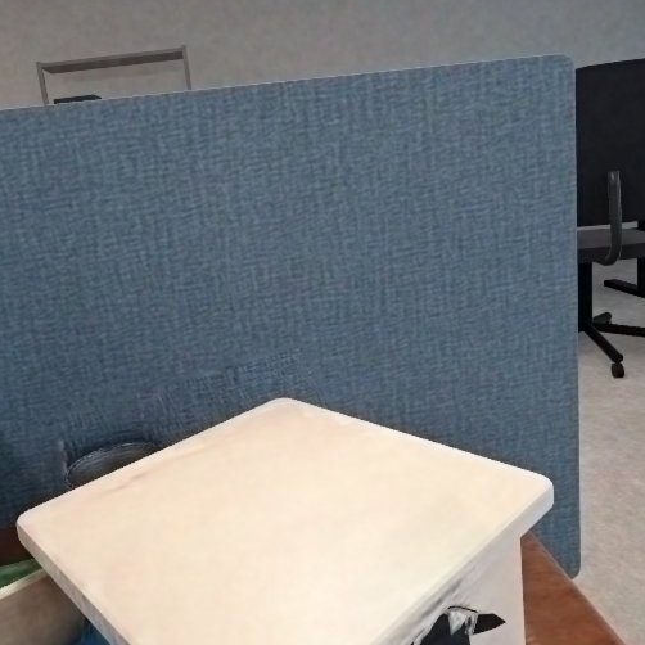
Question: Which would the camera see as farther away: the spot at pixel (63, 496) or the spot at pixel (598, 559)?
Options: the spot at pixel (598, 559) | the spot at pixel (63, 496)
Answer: the spot at pixel (598, 559)

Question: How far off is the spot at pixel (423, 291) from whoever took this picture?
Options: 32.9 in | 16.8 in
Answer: 16.8 in

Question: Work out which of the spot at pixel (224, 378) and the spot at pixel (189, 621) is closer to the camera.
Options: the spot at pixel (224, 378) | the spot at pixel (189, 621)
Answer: the spot at pixel (189, 621)

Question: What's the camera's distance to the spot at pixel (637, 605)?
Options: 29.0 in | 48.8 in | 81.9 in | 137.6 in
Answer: 48.8 in

